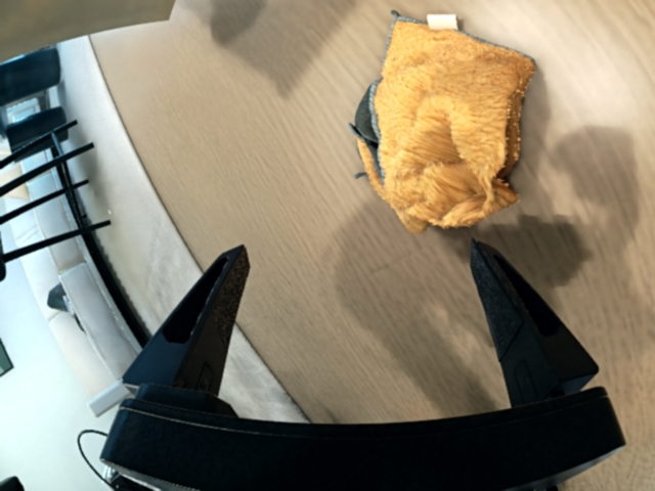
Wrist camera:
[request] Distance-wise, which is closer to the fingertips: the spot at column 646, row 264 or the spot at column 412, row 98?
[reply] The spot at column 412, row 98.
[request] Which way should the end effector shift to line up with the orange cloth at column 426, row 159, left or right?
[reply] Right.
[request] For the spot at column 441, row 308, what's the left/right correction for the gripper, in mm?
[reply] Right by 85 millimetres.
